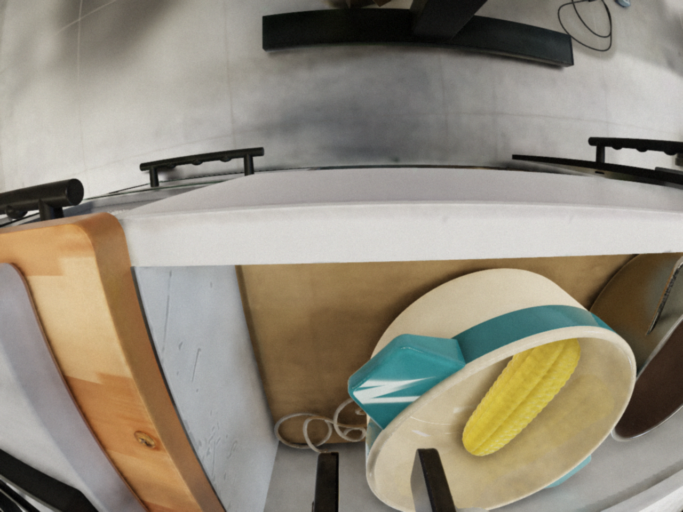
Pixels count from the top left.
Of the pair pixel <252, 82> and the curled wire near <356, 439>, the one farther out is pixel <252, 82>.
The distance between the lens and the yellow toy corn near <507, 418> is 14cm.
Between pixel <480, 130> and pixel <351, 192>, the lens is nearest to pixel <351, 192>.
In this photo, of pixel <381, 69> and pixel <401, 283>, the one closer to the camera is pixel <401, 283>.
